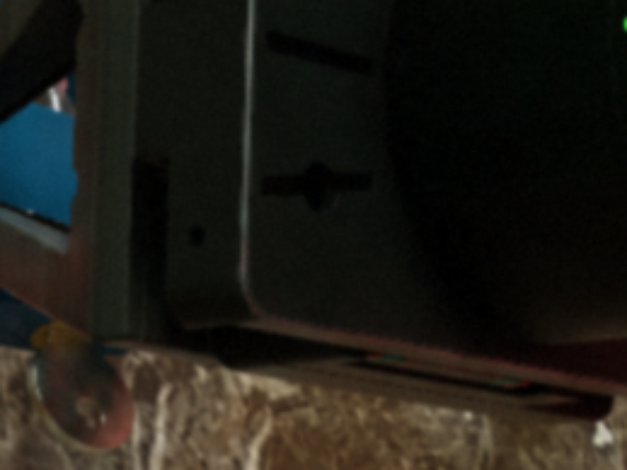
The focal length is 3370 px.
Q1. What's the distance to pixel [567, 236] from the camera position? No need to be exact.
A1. 0.38 m.

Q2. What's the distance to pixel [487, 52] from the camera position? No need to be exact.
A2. 0.38 m.

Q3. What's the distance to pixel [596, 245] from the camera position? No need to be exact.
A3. 0.38 m.

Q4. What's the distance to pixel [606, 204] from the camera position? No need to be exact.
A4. 0.38 m.

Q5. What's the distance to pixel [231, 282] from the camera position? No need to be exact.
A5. 0.38 m.

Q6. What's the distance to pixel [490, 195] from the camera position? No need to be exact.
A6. 0.39 m.

